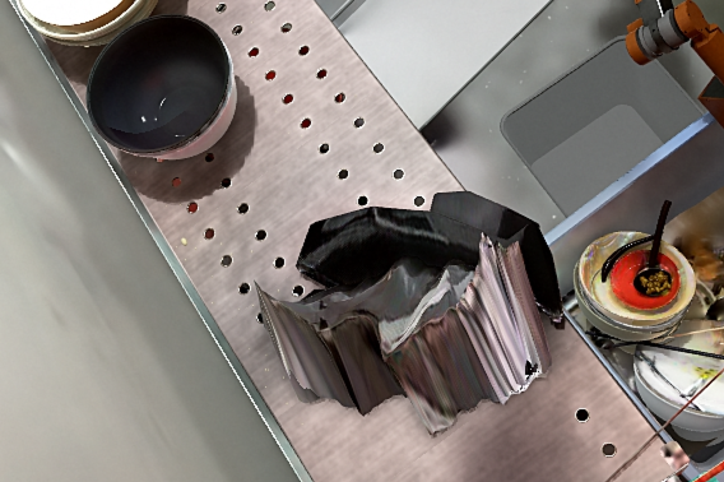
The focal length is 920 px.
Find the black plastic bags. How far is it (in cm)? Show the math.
Pixel: (412, 318)
Opposite edges: (275, 348), (559, 286)
Span in pixels = √((559 - 275)² + (348 - 286)²) = 291 px
Actual span ≈ 26.8 cm
Depth = focal length · actual span / span in pixels = 920 · 26.8 / 291 = 84.7 cm
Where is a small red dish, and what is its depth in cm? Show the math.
Pixel: (627, 268)
Opposite edges: (610, 279), (680, 279)
Span in pixels = 680 - 610 = 70 px
Actual span ≈ 10.1 cm
Depth = focal length · actual span / span in pixels = 920 · 10.1 / 70 = 132.7 cm
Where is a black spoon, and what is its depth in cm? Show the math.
Pixel: (651, 278)
Opposite edges: (633, 281), (671, 281)
Span in pixels = 671 - 633 = 38 px
Actual span ≈ 5.5 cm
Depth = focal length · actual span / span in pixels = 920 · 5.5 / 38 = 133.2 cm
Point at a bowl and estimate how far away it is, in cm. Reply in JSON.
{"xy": [166, 69], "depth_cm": 96.7}
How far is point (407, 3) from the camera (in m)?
1.873
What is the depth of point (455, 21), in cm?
183.5
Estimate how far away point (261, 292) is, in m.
0.850
